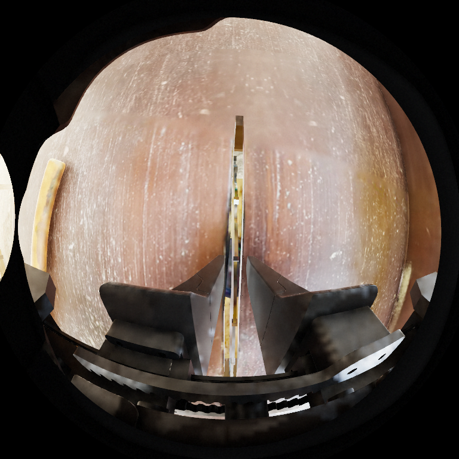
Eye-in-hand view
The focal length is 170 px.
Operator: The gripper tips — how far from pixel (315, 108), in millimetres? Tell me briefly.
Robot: 158 millimetres away.
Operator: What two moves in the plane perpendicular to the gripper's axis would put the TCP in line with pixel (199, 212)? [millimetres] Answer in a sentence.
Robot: Move the gripper 25 millimetres to the left and 29 millimetres up.
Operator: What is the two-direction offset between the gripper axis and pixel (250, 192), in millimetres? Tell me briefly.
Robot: You'd go 11 millimetres to the right and 43 millimetres up.
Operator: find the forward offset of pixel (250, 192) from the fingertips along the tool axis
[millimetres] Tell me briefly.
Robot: Looks like 26 millimetres.
